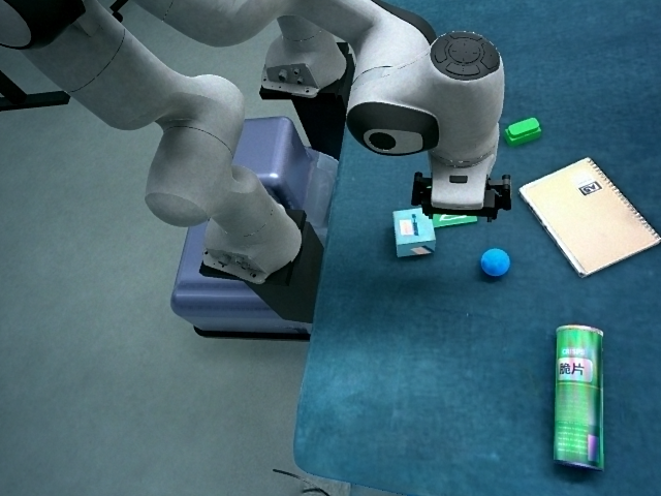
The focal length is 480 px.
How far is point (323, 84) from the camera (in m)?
1.19
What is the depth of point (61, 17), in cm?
43.9
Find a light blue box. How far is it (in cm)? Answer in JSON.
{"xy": [421, 228], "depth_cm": 92.4}
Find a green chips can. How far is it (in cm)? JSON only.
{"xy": [571, 426], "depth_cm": 72.4}
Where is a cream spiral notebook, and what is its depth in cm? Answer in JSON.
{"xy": [581, 199], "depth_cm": 92.9}
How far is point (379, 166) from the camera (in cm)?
108.3
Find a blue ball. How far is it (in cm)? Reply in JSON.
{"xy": [496, 260], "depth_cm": 87.6}
